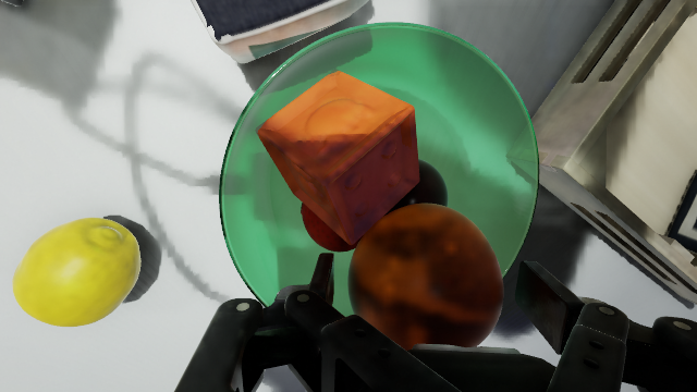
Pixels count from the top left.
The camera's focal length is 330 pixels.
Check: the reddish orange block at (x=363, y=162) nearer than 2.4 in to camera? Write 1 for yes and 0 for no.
0
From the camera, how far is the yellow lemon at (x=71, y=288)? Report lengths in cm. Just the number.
15.9
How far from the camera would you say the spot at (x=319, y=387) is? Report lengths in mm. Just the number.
102
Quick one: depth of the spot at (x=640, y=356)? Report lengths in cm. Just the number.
10.1
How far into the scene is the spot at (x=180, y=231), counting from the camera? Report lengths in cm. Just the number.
21.5
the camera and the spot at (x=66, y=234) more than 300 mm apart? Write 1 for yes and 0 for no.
0
